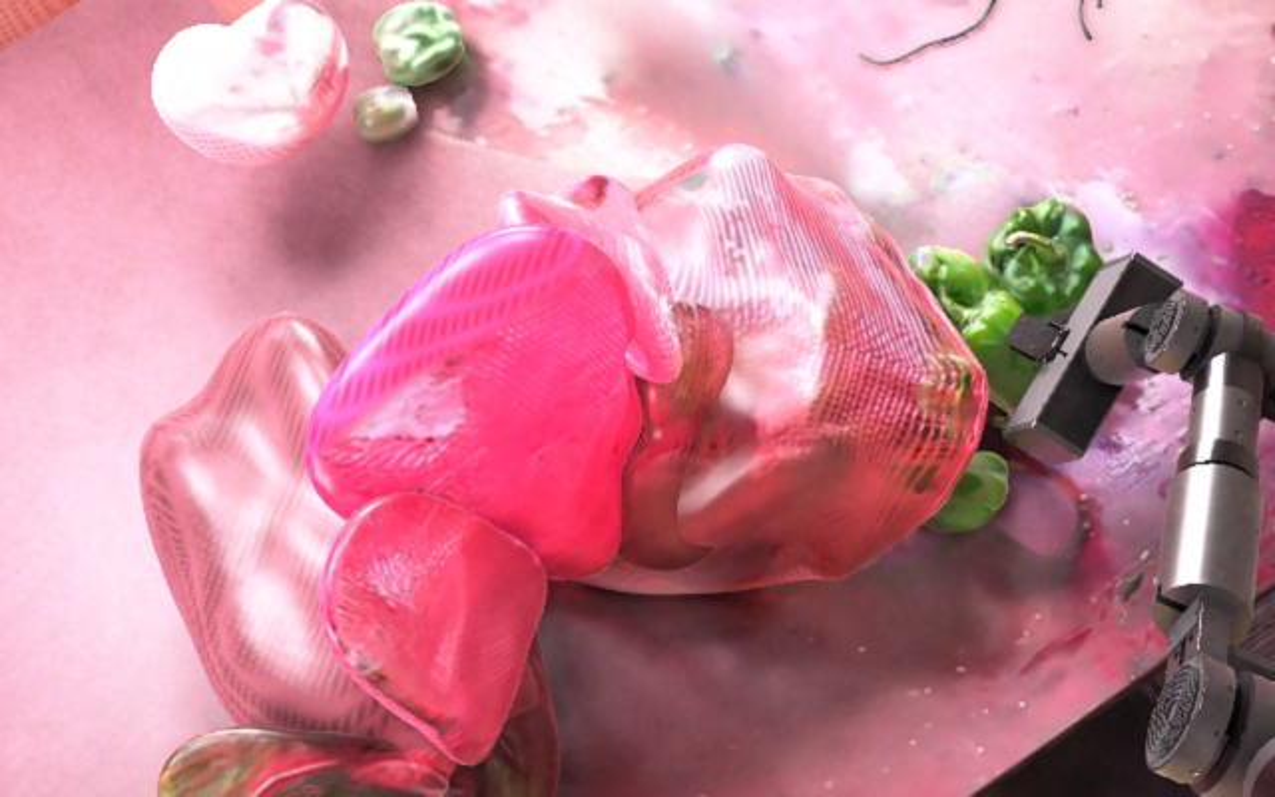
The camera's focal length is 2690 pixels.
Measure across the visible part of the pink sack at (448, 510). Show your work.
Physical span ≈ 36.9 cm
Edges: (143, 510), (623, 510)
Span in pixels = 623 - 143 = 480 px
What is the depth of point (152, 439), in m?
2.037
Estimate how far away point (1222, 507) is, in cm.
165.3
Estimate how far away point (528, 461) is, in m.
1.881
